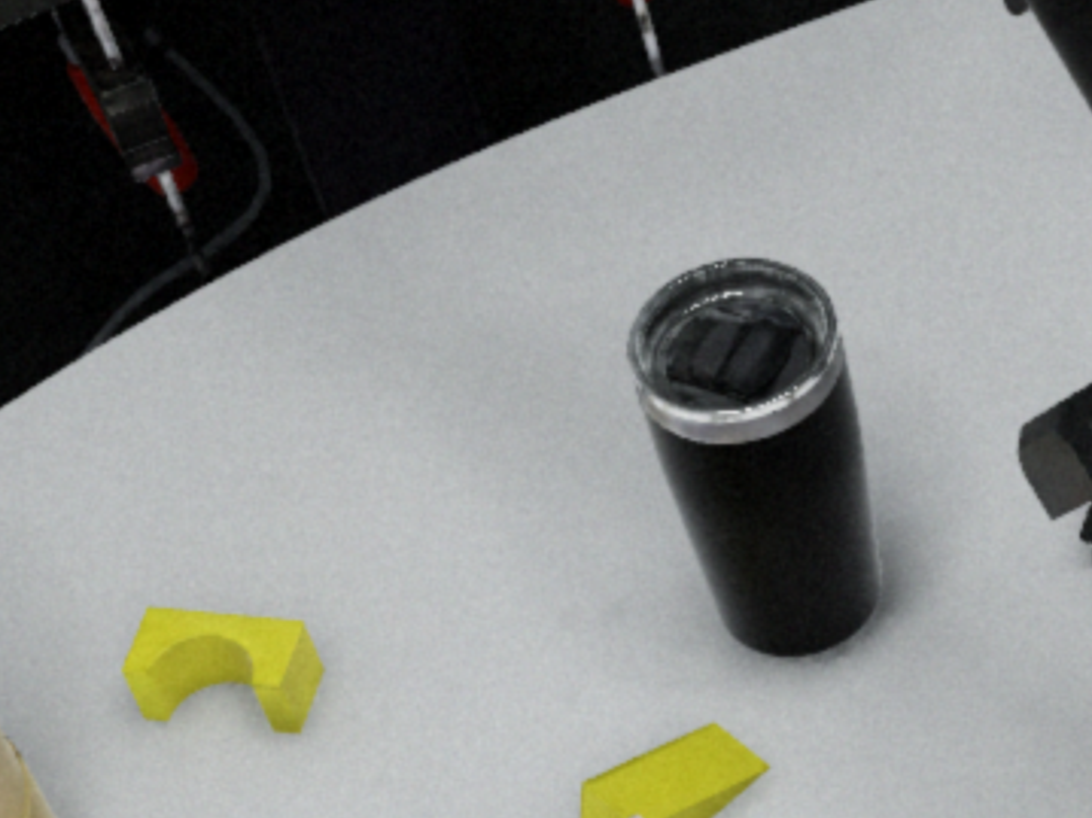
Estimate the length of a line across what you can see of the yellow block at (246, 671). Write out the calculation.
True size ~ 6.9 cm
Edges: (125, 660), (322, 679)
Size in pixels = sqrt((322 - 125)**2 + (679 - 660)**2) = 198 px
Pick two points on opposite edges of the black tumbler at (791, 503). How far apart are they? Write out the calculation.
True size ~ 6.5 cm
Edges: (684, 531), (869, 484)
Size in pixels = sqrt((869 - 684)**2 + (531 - 484)**2) = 191 px
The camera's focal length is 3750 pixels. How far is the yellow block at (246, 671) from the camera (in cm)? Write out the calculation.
Distance = focal length * true size / size in pixels = 3750 * 6.9 / 198 = 130.7 cm
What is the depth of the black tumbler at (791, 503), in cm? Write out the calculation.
Distance = focal length * true size / size in pixels = 3750 * 6.5 / 191 = 127.6 cm
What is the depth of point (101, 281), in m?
2.490
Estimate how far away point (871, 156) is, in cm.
148.2
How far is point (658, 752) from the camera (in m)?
1.301
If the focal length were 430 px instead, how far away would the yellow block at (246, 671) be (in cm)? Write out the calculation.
Distance = focal length * true size / size in pixels = 430 * 6.9 / 198 = 15.0 cm
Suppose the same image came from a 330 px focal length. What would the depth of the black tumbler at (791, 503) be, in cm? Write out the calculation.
Distance = focal length * true size / size in pixels = 330 * 6.5 / 191 = 11.2 cm
